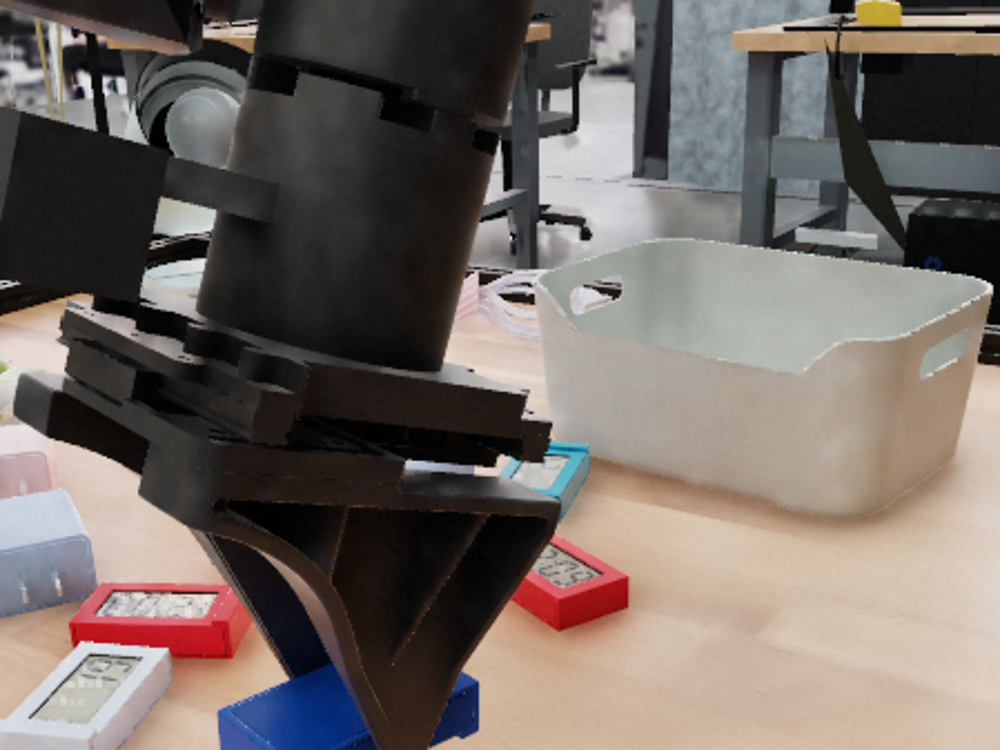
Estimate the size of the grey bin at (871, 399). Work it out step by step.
Actual size: about 20.0 cm
Edges: (541, 348), (966, 406)
Size in pixels = sqrt((966 - 541)^2 + (406 - 348)^2) = 429 px
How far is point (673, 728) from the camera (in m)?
0.427
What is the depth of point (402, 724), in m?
0.324
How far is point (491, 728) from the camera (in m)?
0.431
